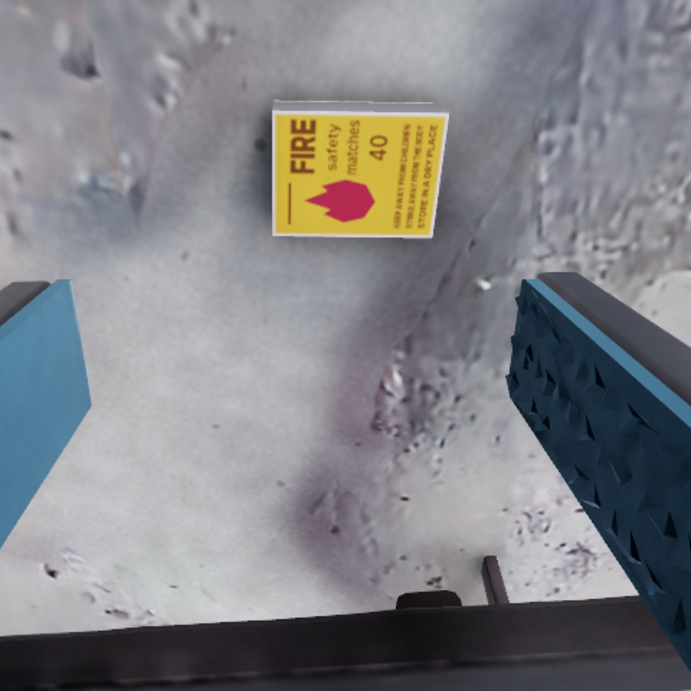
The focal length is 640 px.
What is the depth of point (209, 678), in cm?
8.8
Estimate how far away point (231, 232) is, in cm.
20.9
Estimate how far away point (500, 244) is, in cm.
21.3
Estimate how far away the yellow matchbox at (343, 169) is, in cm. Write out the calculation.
Real span ~ 4.8 cm
Edges: (272, 169), (441, 169)
Span in pixels = 441 - 272 = 169 px
Depth = focal length * real span / span in pixels = 640 * 4.8 / 169 = 18.2 cm
